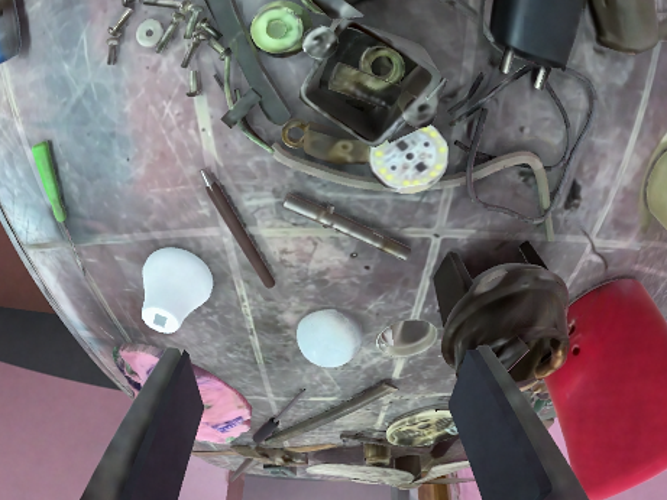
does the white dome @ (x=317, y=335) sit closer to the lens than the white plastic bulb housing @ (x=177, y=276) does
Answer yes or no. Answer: no
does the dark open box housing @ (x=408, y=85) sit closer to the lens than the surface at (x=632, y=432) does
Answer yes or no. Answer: yes
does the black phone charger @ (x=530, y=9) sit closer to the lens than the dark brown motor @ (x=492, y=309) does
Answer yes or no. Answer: yes
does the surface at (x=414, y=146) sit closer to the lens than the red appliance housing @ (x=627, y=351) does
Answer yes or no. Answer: yes
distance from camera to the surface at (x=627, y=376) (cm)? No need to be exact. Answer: 19 cm
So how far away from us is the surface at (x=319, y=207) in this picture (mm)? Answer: 203 mm
